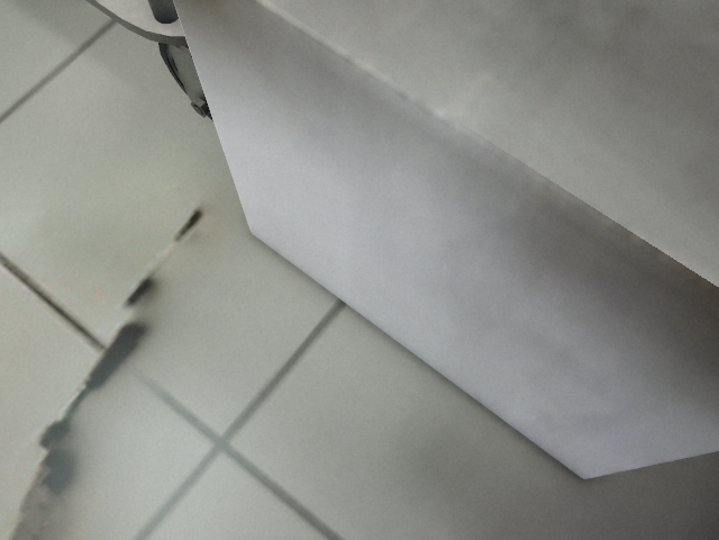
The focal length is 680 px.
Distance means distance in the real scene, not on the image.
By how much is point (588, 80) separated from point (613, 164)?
4.5 cm

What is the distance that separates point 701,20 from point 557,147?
0.342 ft

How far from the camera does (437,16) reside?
0.331m

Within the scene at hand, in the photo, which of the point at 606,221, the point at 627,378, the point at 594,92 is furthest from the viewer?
the point at 627,378

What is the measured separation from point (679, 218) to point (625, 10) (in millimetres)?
112

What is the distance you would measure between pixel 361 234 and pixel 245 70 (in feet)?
0.487

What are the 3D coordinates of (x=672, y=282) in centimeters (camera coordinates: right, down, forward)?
(13.5, 0.6, 29.6)

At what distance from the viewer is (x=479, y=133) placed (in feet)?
1.011

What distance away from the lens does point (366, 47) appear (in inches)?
12.76

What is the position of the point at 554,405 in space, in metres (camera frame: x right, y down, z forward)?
(0.147, 0.102, 0.518)

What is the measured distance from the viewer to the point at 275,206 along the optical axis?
1.900 feet

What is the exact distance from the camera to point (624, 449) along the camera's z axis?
495 mm

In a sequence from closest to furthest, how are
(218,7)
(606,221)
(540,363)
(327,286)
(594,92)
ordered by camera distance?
(606,221) → (594,92) → (218,7) → (540,363) → (327,286)

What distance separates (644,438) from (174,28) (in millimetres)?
428

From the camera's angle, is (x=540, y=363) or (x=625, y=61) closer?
(x=625, y=61)

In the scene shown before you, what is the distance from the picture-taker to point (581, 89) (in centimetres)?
31.7

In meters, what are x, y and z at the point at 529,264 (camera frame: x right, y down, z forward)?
(0.091, -0.003, 0.367)

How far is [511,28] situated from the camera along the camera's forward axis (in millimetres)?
329

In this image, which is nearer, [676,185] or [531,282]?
[676,185]

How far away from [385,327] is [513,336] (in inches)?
8.25

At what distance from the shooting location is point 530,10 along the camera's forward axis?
0.333 metres

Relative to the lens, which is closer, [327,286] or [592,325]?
[592,325]

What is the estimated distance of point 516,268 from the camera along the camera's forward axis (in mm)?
380
